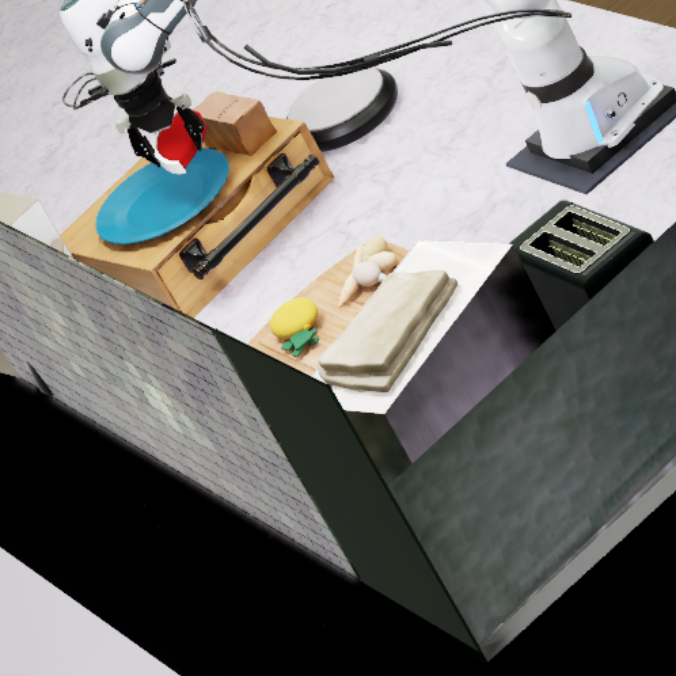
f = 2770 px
How far apart are the blue plate at (182,196) and the small brown box at (245,133) in real space, point to point?
A. 0.5 ft
B. 1.5 ft
C. 0.7 ft
D. 1.0 ft
=> A. 0.5 ft
Which object lies further away from the lens, the blue plate at (182,196) or the spot at pixel (528,557)?
A. the blue plate at (182,196)
B. the spot at pixel (528,557)
=> A. the blue plate at (182,196)
Estimate how far from the lens the yellow plush fruit at (284,321) is.
A. 6.8 ft
B. 14.7 ft
=> B. 14.7 ft
the folded beige towel at (406,304) or the small brown box at (245,133) nearer to camera
A. the folded beige towel
B. the small brown box
=> A. the folded beige towel
Estimate the distance between the camera and the plush toy at (365,257).
A. 14.9 ft
B. 29.7 ft
=> A. 14.9 ft
How far back from the spot at pixel (621,388) is the spot at pixel (215,231) along the optical axis?
A. 1.7 ft
B. 3.1 ft
=> B. 3.1 ft
What is the true 3D distance from the spot at pixel (528,557) to the spot at pixel (19,152)?
A. 12.0 ft
B. 2.2 ft
C. 6.8 ft
D. 3.9 ft
=> C. 6.8 ft
